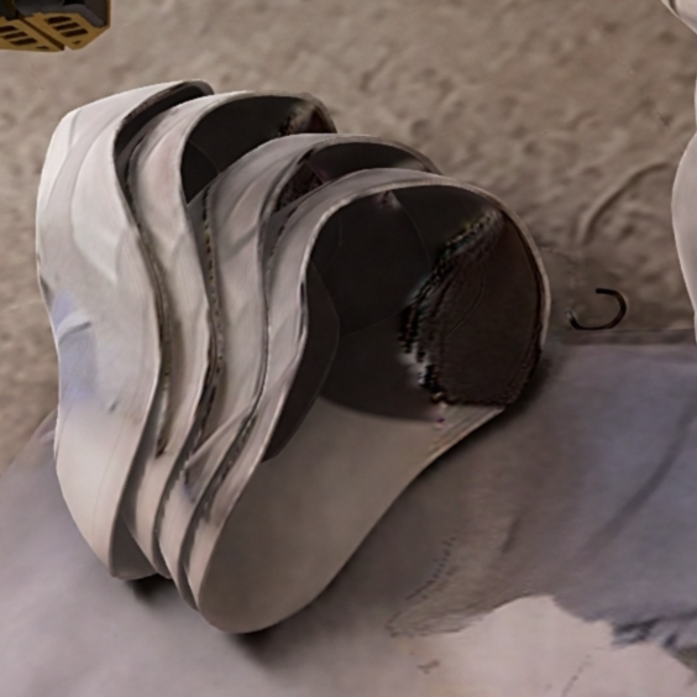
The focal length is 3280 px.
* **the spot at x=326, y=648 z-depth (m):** 1.37
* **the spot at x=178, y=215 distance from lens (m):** 1.41
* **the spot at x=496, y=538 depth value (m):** 1.40
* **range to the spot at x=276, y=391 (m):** 1.34
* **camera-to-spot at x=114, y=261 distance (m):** 1.42
